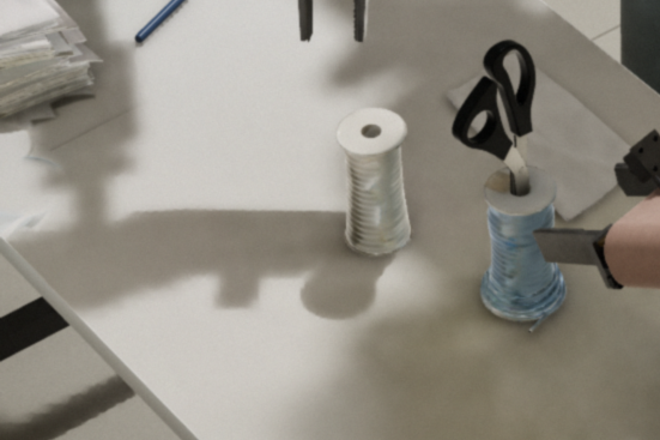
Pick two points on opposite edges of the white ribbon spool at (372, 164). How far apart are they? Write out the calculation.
Real span ≈ 11.7 cm
Edge pixels: (369, 107), (378, 256)
Span in the image = √((378 − 369)² + (256 − 107)²) = 149 px
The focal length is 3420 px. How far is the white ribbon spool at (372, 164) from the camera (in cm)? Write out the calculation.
Depth = focal length × real span / span in the image = 3420 × 11.7 / 149 = 268.6 cm
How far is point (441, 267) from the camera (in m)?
2.598
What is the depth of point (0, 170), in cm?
269.5
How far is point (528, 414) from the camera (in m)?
2.484
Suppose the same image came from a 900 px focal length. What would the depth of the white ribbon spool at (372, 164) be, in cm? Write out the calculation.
Depth = focal length × real span / span in the image = 900 × 11.7 / 149 = 70.7 cm
